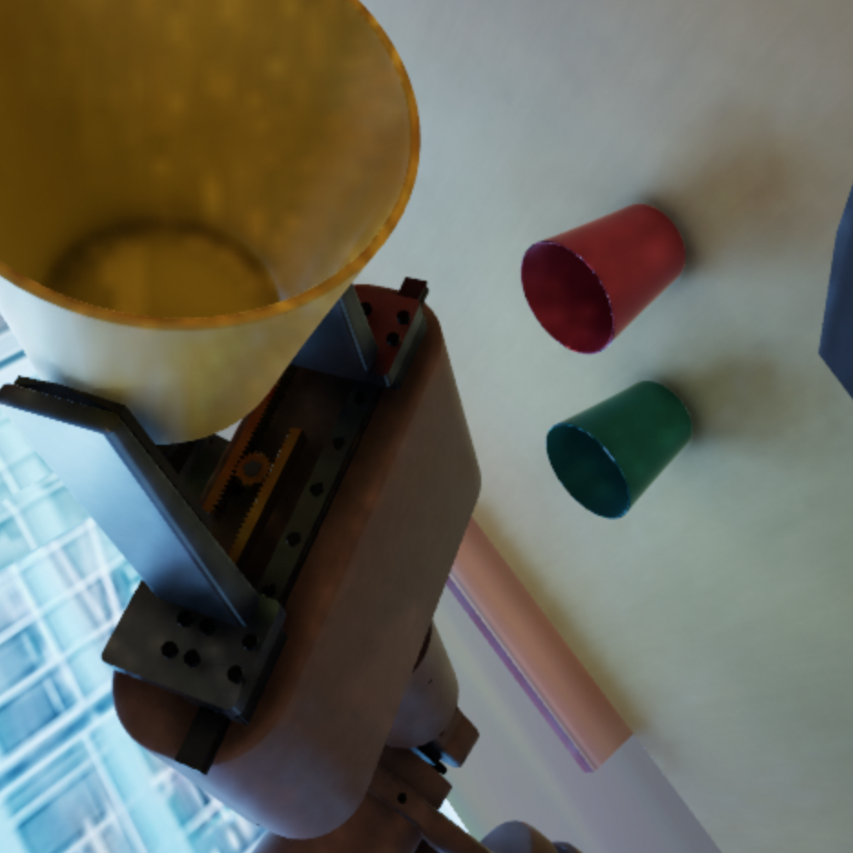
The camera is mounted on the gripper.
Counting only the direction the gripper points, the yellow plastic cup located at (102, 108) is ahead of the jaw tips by 0.108 meters.
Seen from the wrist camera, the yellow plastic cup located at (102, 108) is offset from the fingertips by 0.053 meters left.
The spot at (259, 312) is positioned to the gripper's left.
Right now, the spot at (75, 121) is 0.122 meters from the gripper tips.
